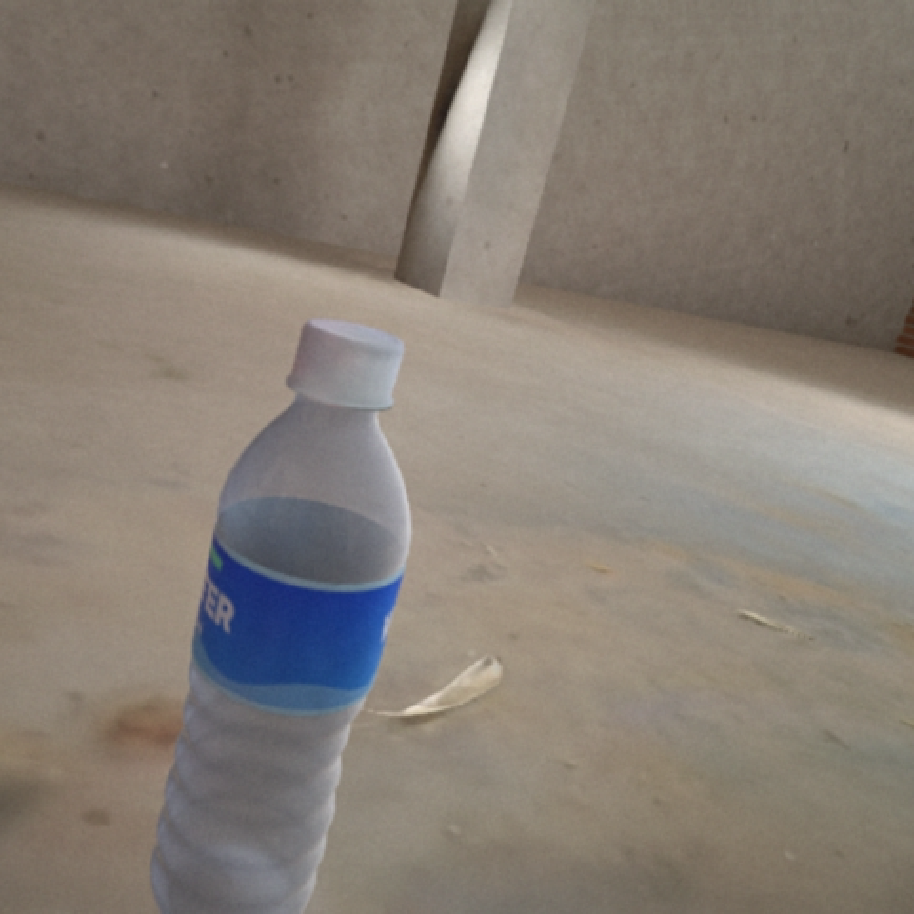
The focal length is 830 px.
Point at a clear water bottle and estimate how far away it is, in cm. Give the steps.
Pixel: (256, 814)
Edge pixels: (192, 647), (374, 681)
Span in pixels = sqrt((374 - 192)**2 + (681 - 647)**2) = 185 px
Physical span ~ 6.0 cm
Distance = focal length * physical span / span in pixels = 830 * 6.0 / 185 = 26.9 cm
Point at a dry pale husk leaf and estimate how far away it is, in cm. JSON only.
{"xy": [463, 688], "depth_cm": 49.3}
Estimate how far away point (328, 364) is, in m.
0.241
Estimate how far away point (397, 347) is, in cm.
24.7
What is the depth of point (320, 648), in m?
0.254
